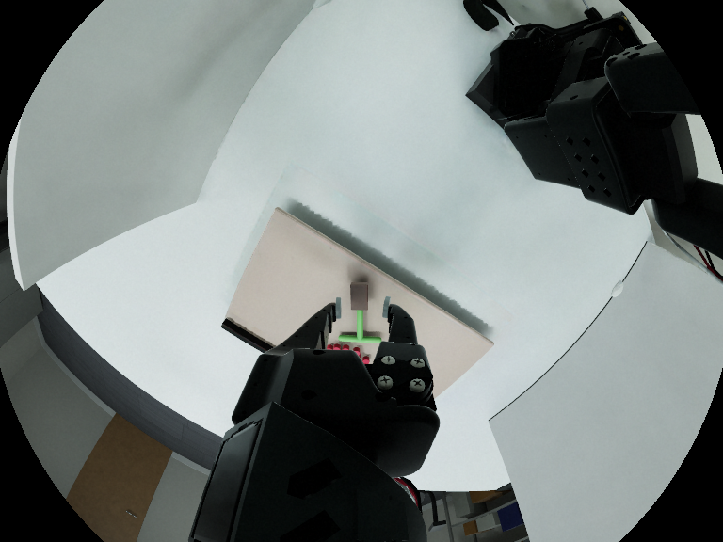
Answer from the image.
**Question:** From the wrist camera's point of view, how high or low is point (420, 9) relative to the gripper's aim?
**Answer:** A correction of 21.1 cm up.

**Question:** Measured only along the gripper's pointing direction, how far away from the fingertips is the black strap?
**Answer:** 2.6 cm from the fingertips.

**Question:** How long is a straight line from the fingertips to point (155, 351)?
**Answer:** Distance is 28.0 cm.

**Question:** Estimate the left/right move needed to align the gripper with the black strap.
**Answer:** 9.0 cm right or so.

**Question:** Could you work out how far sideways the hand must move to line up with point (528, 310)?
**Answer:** From here, 16.2 cm right.

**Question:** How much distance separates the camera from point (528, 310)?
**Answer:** 21.4 cm from the camera.

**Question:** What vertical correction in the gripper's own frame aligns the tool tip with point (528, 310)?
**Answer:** Move 3.6 cm down.

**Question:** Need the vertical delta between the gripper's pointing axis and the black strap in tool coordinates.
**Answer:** About 20.4 cm up.

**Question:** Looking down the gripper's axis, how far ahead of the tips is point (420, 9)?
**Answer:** 3.7 cm in the pointing direction.

